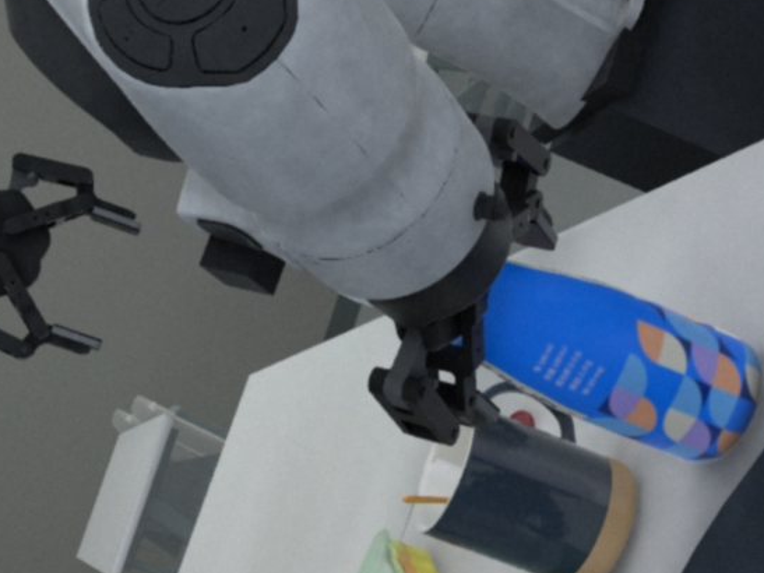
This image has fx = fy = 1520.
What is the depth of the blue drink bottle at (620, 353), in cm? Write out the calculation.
Physical size: about 6.7 cm
Endpoints: (593, 424), (643, 297)
Size in the image = sqrt((643 - 593)^2 + (424 - 297)^2) = 136 px
Depth = focal length * physical size / size in the image = 1520 * 6.7 / 136 = 74.9 cm
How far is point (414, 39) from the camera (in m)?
1.191
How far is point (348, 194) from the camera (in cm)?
52.1
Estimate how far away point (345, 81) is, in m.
0.481
